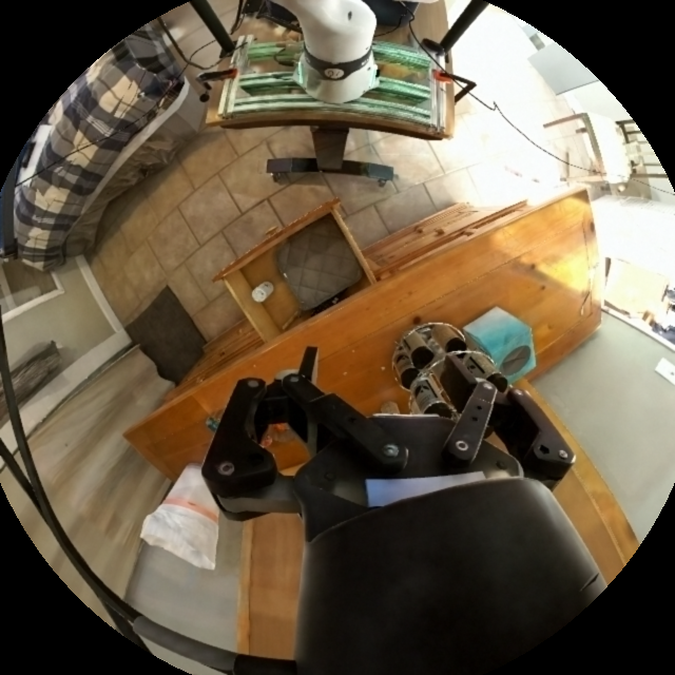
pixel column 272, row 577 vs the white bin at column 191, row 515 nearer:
pixel column 272, row 577
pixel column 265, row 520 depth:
585 mm
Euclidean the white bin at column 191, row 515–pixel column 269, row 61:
1236 mm
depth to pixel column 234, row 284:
646 mm
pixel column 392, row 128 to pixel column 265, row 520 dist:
1110 mm
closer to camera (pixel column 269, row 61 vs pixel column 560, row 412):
pixel column 269, row 61
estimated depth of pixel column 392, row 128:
460 mm
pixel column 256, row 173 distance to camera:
1092 mm
